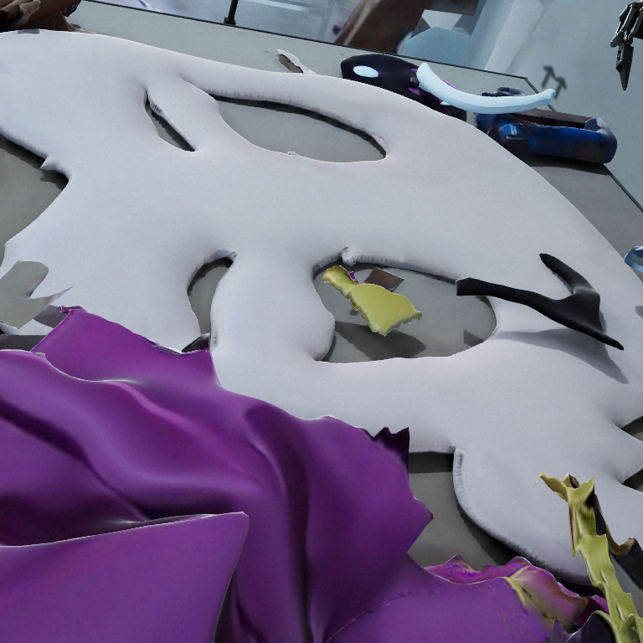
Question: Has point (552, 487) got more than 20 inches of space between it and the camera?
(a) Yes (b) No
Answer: a

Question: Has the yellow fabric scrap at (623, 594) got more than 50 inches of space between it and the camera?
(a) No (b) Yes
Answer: a

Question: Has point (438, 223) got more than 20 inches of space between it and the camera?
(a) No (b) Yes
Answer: b

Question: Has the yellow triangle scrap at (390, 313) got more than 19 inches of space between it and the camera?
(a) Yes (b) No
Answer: a

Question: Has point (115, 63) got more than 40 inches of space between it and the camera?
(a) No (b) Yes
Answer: b

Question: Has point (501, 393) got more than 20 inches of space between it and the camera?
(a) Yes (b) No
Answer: a

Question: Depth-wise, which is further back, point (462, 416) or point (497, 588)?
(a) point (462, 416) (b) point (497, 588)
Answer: a

